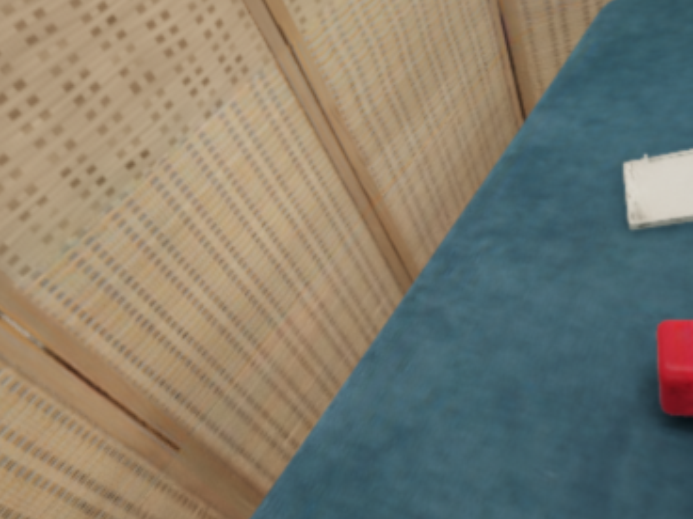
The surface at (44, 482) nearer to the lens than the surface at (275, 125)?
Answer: yes
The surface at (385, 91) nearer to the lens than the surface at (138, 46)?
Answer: no
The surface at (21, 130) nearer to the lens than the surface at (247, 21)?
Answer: yes
